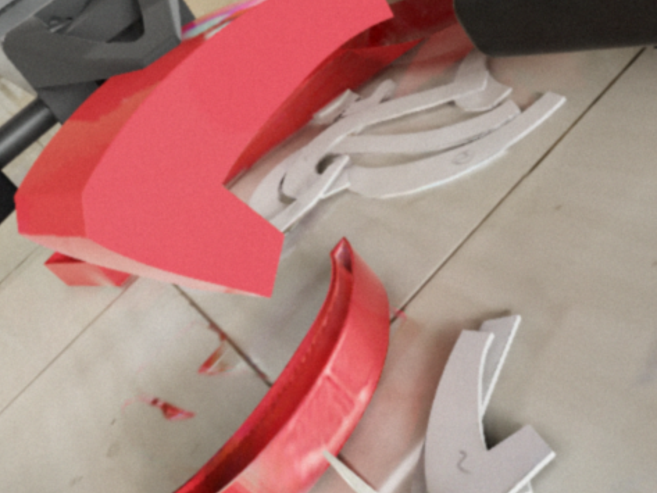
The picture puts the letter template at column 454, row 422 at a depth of 16.0 in.
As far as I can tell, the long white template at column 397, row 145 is 26.5 in from the camera.
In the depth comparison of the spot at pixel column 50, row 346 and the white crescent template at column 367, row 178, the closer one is the white crescent template at column 367, row 178.
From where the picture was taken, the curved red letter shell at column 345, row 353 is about 18.0 in away.
